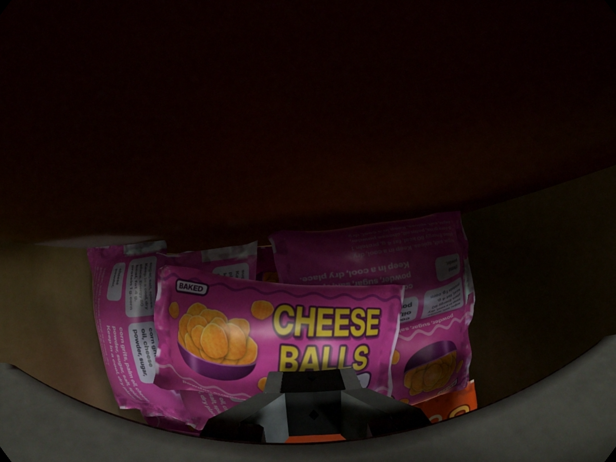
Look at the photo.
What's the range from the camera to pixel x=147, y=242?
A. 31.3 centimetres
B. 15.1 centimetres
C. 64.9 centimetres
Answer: B
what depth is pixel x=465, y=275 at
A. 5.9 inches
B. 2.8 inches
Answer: A
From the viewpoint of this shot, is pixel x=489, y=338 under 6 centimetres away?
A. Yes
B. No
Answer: B
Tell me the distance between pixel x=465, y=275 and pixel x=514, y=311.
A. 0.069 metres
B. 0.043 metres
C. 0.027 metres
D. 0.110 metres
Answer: B
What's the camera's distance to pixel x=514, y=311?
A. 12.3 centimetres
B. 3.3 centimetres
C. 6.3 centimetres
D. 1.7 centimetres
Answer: A
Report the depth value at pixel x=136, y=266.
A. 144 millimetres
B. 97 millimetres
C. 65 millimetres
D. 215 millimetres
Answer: A
